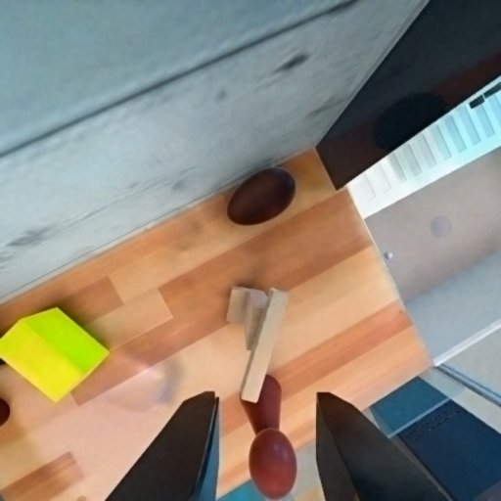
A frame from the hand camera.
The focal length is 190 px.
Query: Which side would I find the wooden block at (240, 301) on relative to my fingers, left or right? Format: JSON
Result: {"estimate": "left"}
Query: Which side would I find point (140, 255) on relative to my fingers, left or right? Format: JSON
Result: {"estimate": "left"}
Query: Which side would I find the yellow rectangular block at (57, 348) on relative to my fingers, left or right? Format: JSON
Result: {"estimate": "left"}
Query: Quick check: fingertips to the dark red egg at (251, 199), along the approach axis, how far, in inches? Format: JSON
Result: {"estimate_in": 3.0}
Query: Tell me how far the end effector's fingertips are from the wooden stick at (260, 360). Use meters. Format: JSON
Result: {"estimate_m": 0.045}
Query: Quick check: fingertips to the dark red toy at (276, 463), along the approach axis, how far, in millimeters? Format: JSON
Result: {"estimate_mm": 42}
